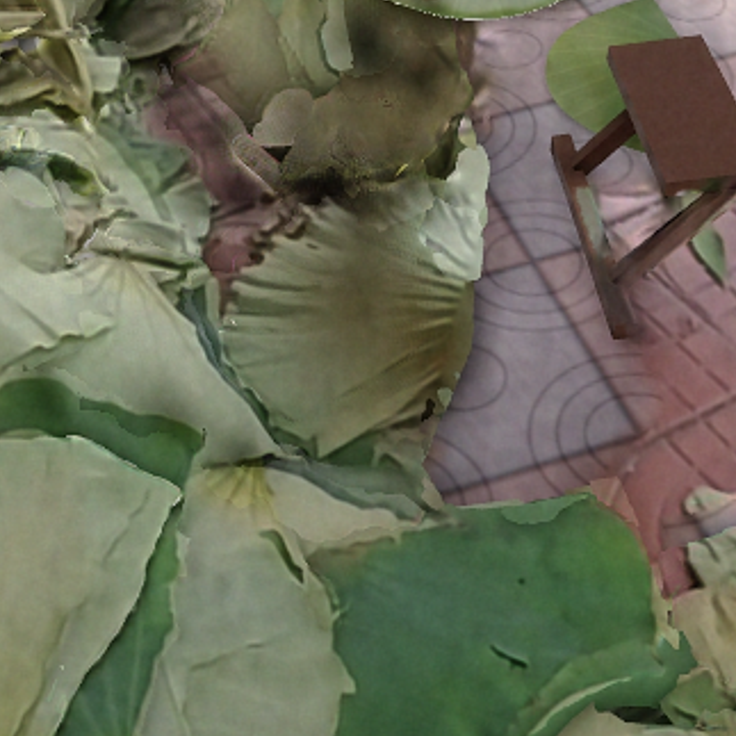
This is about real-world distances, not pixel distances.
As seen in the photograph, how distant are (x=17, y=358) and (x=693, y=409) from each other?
0.729 metres

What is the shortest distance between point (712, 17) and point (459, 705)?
1280mm

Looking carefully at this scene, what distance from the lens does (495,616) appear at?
1.018 metres

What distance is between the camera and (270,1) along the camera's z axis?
1.973 metres

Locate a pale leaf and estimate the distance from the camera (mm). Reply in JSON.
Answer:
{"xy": [213, 723], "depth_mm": 915}

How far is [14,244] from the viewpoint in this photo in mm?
1180

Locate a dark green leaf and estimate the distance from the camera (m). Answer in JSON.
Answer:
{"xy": [459, 623], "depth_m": 1.000}

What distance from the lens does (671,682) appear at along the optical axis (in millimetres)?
1032

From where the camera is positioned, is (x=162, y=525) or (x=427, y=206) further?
(x=427, y=206)

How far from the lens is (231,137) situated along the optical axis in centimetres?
172.4

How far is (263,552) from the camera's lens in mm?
995

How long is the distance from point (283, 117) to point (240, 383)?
0.558 m

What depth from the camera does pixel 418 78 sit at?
1.787 m

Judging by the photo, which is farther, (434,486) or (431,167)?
(431,167)

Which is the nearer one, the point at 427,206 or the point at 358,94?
the point at 427,206

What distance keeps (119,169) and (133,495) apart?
0.665m

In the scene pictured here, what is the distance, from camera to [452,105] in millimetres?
1736

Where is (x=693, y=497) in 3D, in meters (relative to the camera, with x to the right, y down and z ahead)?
(0.337, 0.135, 1.252)

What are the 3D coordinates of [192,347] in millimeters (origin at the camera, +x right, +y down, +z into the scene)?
(-180, -21, 1220)
